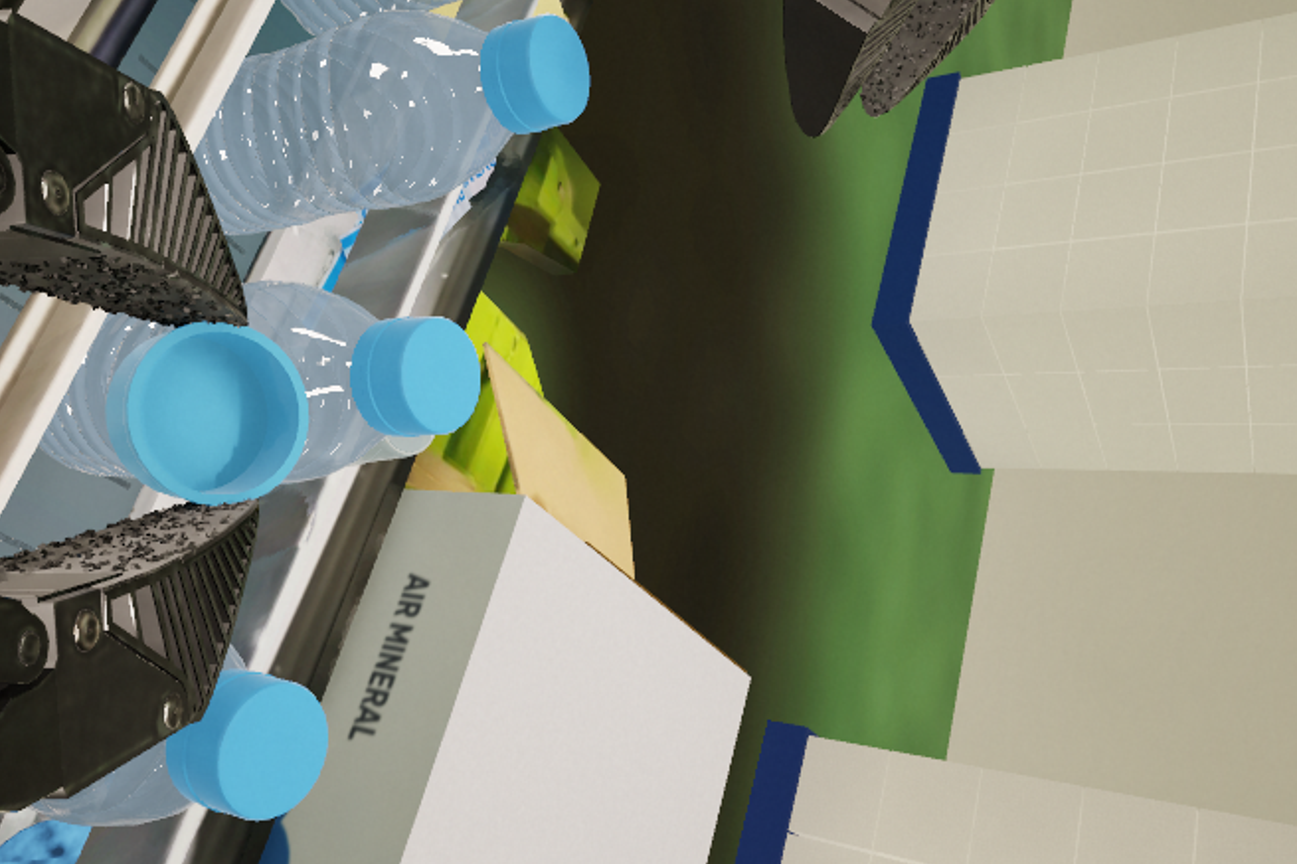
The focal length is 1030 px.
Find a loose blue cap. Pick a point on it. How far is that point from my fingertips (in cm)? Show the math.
Where the fingertips would meet: at (223, 414), depth ≈ 19.8 cm
Loose blue cap: at (204, 398), depth ≈ 19.8 cm
Forward = object depth - fingertip depth = 19.8 - 19.8 = 0.0 cm
Right of the fingertips ≈ -0.4 cm
Down from the fingertips ≈ -0.3 cm
Total distance = √(forward² + right² + down²) = √(0.0² + (-0.4)² + (-0.3)²) = 0.5 cm
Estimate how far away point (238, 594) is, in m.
0.177
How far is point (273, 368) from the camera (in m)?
0.197
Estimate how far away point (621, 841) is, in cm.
64.6
